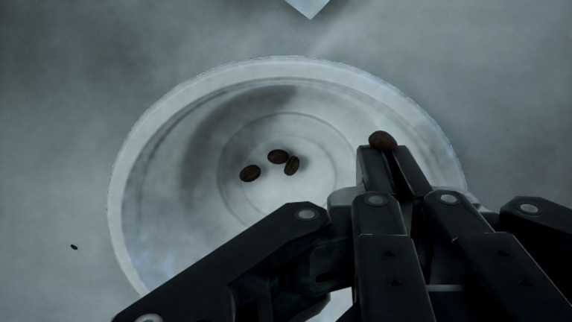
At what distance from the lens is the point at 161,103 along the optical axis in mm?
184

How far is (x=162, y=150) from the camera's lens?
21.1 cm

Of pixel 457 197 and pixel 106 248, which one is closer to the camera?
pixel 457 197

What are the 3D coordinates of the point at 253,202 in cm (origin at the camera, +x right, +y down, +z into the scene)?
(-1.7, 2.2, 26.3)

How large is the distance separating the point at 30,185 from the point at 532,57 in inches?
10.37

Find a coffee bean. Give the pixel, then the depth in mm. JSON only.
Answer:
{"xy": [390, 144], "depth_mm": 160}

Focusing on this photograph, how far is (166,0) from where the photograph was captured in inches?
8.70

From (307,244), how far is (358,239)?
0.052 feet

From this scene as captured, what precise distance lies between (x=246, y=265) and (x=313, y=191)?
0.523 feet

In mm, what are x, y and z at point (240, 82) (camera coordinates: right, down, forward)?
(-17, -29, 180)

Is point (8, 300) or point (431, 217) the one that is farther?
point (8, 300)

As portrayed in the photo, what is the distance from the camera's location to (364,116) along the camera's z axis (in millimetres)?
233

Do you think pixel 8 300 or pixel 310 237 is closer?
pixel 310 237

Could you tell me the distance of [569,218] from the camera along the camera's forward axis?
115 mm

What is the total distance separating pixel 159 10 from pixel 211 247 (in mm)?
124

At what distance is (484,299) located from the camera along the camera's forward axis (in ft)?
0.296

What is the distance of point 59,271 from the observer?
289 millimetres

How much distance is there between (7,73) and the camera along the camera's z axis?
23.7cm
